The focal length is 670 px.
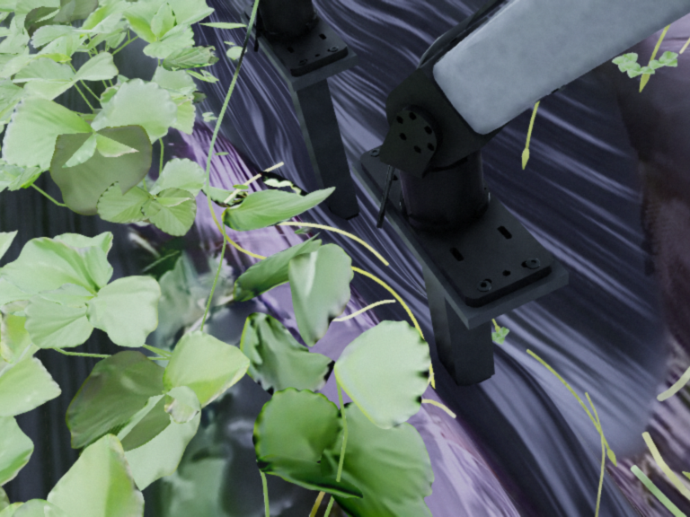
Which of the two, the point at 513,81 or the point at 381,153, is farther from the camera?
the point at 381,153

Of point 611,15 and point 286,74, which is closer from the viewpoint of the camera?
point 611,15

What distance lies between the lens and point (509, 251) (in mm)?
493

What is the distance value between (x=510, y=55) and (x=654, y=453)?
0.552 m

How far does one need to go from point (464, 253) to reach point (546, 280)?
6.1 cm

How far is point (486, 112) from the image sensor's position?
0.399 metres

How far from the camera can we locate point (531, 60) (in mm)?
360

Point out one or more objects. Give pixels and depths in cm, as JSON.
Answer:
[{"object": "runner", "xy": [656, 452], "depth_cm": 74.3}]

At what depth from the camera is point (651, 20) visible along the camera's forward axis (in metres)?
0.302

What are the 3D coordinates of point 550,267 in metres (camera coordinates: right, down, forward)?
(0.144, 0.007, 0.480)

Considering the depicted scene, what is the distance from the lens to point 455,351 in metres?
0.644

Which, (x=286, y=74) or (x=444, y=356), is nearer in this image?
(x=444, y=356)

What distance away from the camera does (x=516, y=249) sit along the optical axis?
493 mm

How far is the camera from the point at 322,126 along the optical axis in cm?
88.6

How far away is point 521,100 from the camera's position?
1.252ft

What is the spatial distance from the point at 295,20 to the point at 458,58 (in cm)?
42.9

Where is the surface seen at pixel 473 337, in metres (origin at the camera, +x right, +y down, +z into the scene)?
(0.121, 0.075, 0.642)

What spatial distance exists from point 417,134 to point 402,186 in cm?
8.2
